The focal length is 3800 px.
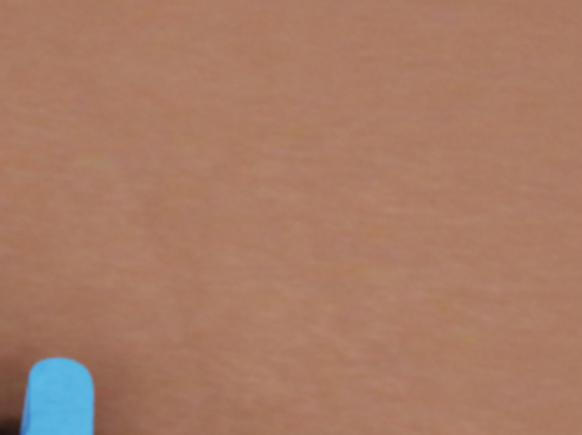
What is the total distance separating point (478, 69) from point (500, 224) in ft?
0.119

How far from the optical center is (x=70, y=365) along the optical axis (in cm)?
51.3

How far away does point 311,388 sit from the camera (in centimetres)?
53.5

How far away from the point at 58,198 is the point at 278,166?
0.035m

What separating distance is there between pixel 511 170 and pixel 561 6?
0.043 metres

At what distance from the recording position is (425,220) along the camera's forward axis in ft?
1.855

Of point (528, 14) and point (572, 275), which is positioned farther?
point (528, 14)

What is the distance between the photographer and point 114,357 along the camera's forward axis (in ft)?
1.750

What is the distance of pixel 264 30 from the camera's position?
23.35 inches

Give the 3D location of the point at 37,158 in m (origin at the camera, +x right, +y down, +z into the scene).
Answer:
(-0.038, -0.009, 0.562)

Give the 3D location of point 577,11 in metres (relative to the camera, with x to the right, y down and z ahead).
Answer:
(0.046, -0.033, 0.609)

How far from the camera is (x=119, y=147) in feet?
1.861

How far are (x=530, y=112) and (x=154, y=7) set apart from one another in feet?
0.200

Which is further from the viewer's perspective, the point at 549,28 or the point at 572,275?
the point at 549,28

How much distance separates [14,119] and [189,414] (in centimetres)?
6.5

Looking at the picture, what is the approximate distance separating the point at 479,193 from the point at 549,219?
0.011m

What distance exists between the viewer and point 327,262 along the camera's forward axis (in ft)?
1.821

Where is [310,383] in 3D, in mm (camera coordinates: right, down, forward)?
(3, 23, 536)

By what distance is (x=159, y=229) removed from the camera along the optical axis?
55.5 centimetres

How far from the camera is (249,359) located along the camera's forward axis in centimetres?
53.7
